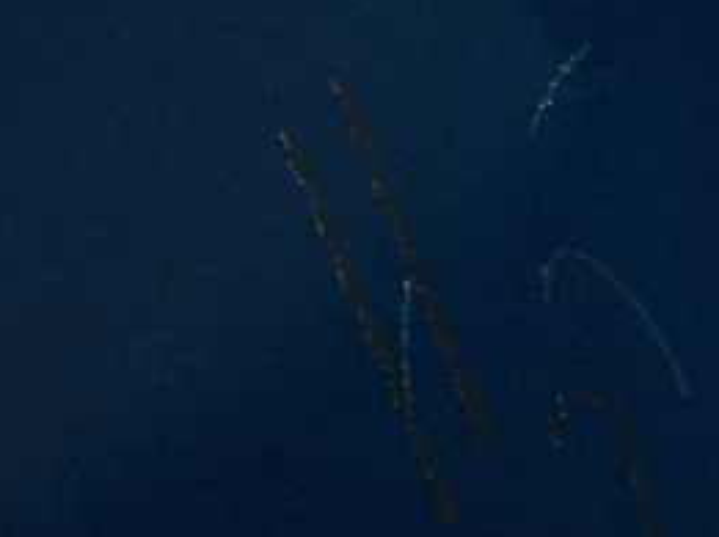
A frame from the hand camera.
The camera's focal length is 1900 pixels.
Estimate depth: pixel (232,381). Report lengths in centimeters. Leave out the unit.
19.3

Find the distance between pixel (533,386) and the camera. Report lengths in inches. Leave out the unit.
7.8

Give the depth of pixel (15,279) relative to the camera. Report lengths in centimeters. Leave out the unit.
19.3

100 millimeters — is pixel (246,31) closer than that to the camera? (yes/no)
no

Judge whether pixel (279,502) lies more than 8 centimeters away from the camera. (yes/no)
yes

